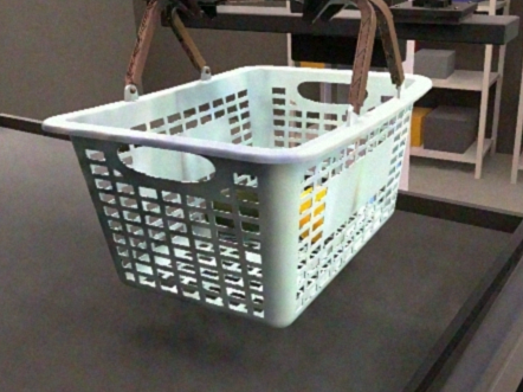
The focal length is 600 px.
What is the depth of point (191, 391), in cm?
57.0
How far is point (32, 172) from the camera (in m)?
1.154
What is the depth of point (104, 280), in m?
0.768
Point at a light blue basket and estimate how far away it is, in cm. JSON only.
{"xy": [207, 143], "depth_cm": 49.9}
